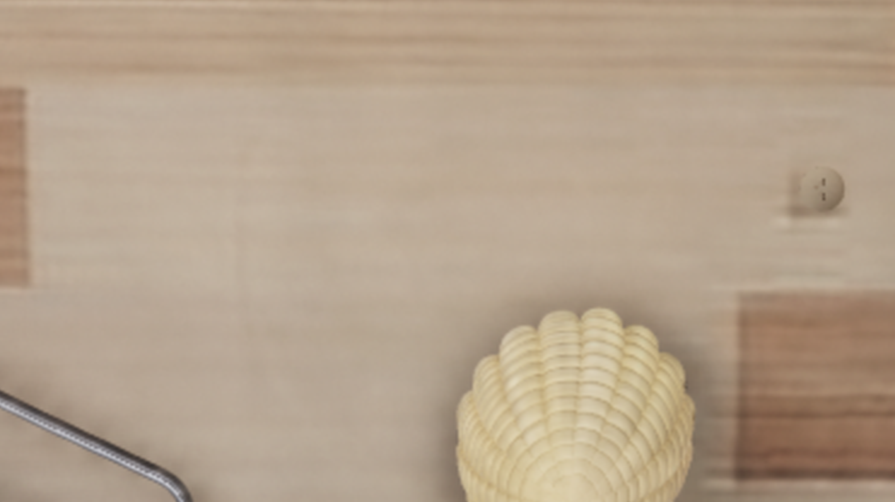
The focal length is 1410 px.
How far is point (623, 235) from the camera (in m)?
0.218
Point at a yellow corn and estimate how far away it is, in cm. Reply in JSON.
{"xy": [597, 430], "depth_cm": 18.6}
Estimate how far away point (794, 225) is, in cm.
21.8
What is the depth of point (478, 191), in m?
0.217
